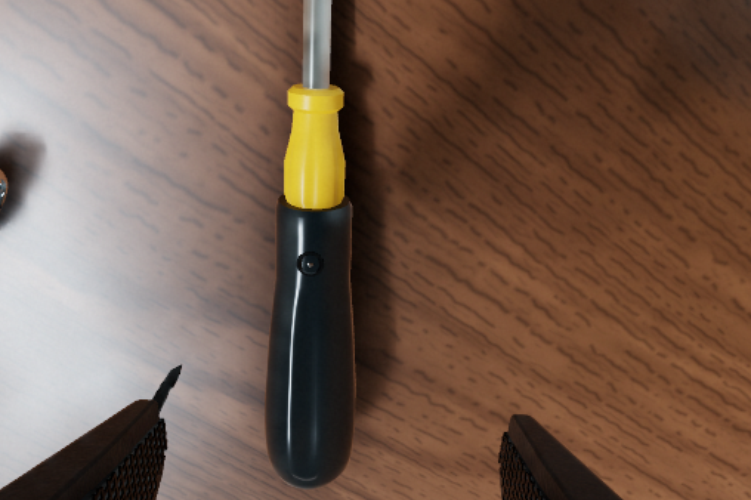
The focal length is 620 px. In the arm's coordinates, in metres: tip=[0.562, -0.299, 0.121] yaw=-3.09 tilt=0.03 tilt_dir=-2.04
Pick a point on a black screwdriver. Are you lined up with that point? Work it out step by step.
Black screwdriver: at (309, 247)
Spot straight below the gripper: (345, 289)
Gap right in the picture ≈ -0.008 m
Gap up in the picture ≈ 0.011 m
Picture right, in the arm's axes = (cos(yaw), sin(yaw)) = (cos(-3.09), sin(-3.09)) = (-0.999, -0.052)
Picture up, in the arm's axes = (-sin(yaw), cos(yaw)) = (0.052, -0.999)
Move = gap right × picture right + gap up × picture up = -0.008 × (-0.999, -0.052) + 0.011 × (0.052, -0.999) = (0.009, -0.011) m
Target = tip + move = (0.562, -0.299) + (0.009, -0.011) = (0.571, -0.310) m
Distance to move = √(0.009² + (-0.011)²) = 0.014 m
Lined up (within 0.02 m)? 0.014 < 0.02, so yes
